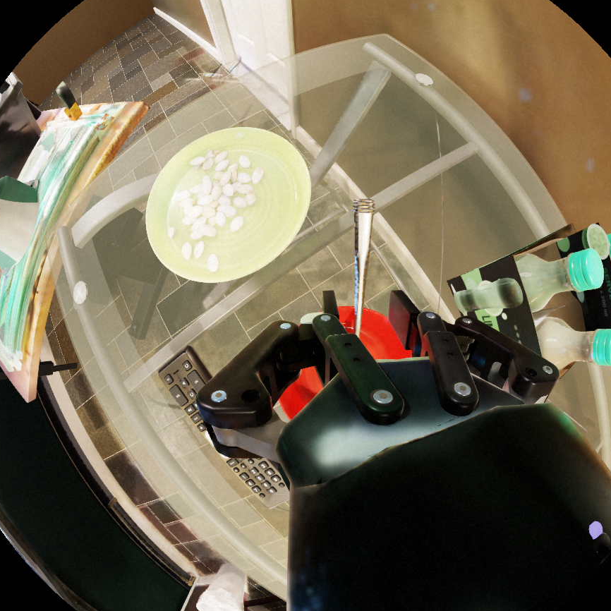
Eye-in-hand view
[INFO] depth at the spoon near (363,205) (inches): 7.1
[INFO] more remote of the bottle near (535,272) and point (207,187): point (207,187)
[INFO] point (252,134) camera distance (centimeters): 26.4
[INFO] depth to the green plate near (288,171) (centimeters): 27.1
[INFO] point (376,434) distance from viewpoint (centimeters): 6.2
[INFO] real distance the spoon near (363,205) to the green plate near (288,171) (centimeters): 13.5
